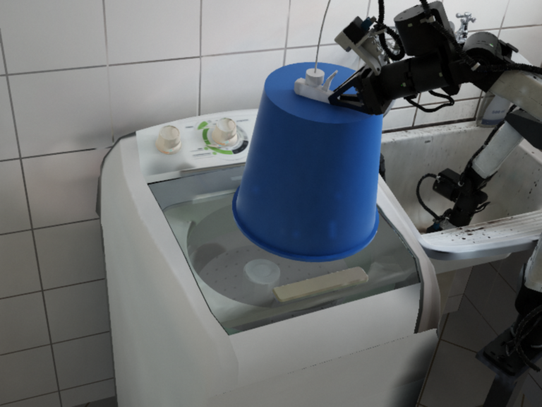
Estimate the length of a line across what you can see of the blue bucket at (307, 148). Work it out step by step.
True size ≈ 29.4 cm
Edges: (292, 259), (335, 105)
Size in the image = sqrt((335 - 292)^2 + (259 - 105)^2) = 160 px
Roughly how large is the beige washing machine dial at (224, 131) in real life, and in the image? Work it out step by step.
True size ≈ 6.1 cm
Edges: (224, 118), (224, 146)
Size in the image = 146 - 118 = 28 px
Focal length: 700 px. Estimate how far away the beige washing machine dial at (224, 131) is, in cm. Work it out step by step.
Depth = focal length * true size / size in the image = 700 * 6.1 / 28 = 152.5 cm
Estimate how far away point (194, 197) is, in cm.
138.9
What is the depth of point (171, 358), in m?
1.218
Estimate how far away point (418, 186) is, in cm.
186.6
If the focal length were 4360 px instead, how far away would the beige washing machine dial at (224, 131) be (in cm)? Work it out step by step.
Depth = focal length * true size / size in the image = 4360 * 6.1 / 28 = 949.9 cm
